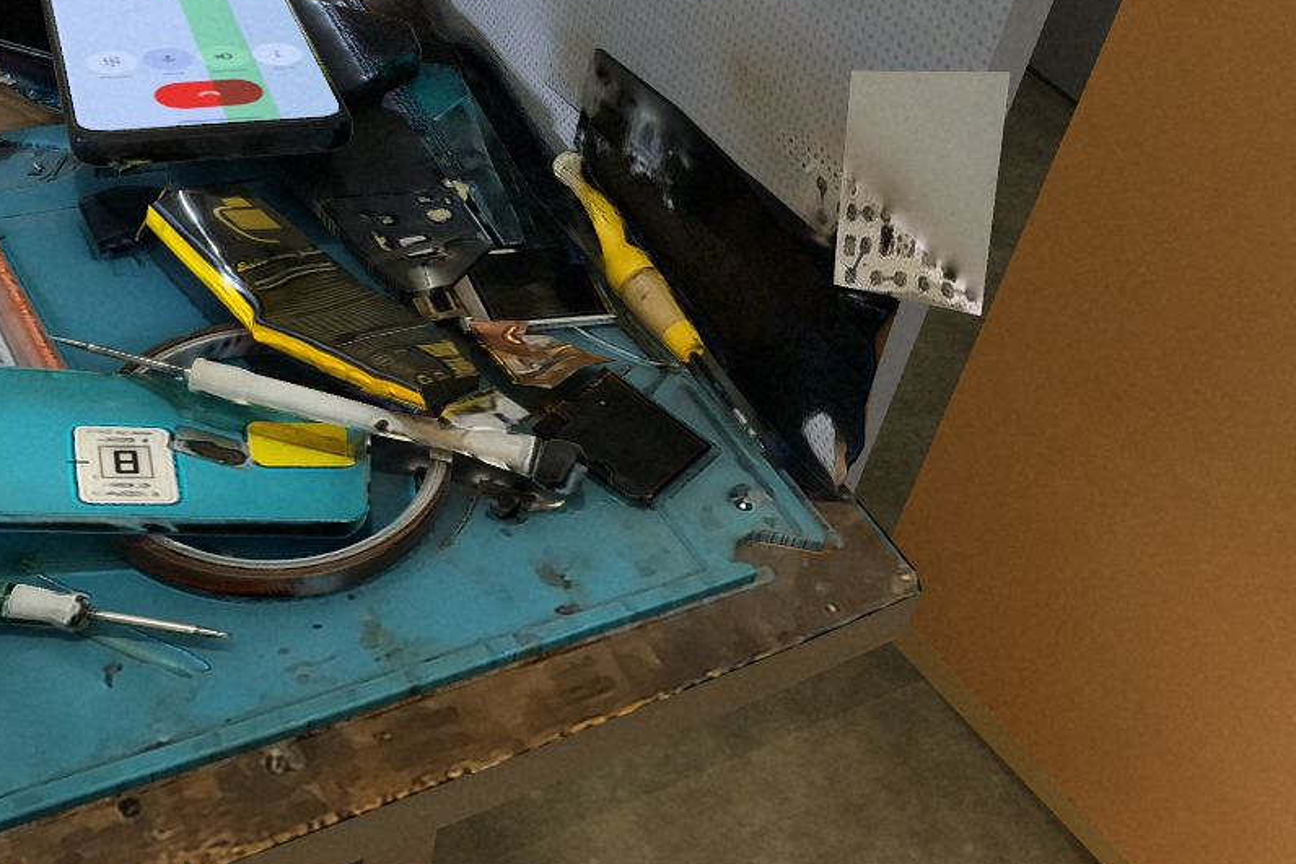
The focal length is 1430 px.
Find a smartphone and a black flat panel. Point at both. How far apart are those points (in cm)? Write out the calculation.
Smartphone: at (184, 39), depth ≈ 41.4 cm
Black flat panel: at (627, 430), depth ≈ 37.7 cm
Offset across the image ≈ 17.1 cm
Depth offset = 41.4 - 37.7 = 3.7 cm
Distance = sqrt(offset across the image^2 + depth offset^2) = sqrt(17.1^2 + 3.7^2) = 17.5 cm
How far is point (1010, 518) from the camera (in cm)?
125.2
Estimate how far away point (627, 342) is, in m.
0.408
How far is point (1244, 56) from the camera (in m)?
0.940
